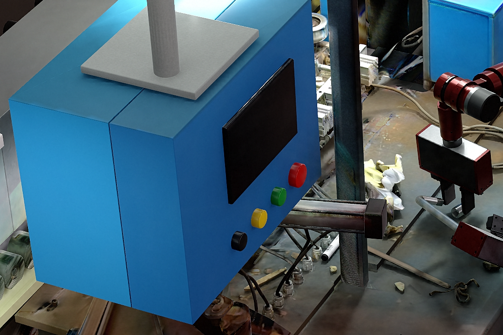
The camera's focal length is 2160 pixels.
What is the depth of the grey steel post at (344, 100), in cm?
387.3
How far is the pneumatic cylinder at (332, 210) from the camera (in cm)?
391.5
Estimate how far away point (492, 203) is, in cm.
424.7
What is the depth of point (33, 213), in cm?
332.6
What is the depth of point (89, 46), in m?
3.329
